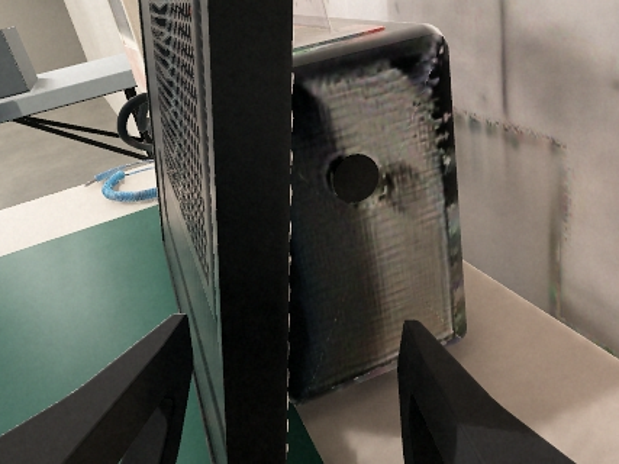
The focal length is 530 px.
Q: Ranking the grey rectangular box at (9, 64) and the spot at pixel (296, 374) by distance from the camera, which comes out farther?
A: the grey rectangular box at (9, 64)
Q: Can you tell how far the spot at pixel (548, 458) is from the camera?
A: 6.2 cm
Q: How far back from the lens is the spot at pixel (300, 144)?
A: 17.9 cm
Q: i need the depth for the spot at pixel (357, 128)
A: 18.3 cm
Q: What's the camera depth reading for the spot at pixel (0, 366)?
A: 31.2 cm
